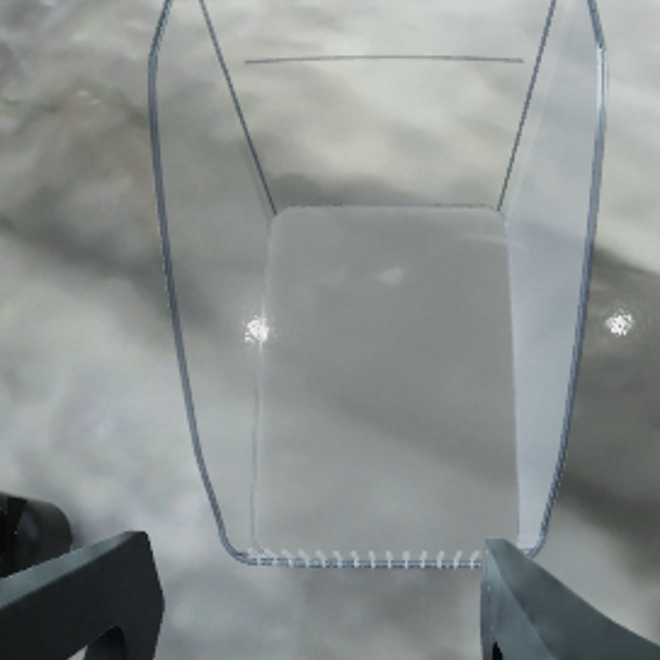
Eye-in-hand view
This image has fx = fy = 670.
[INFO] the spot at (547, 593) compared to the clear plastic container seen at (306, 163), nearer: the spot at (547, 593)
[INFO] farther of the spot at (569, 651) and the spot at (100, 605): the spot at (100, 605)
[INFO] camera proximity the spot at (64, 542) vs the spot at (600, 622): the spot at (600, 622)
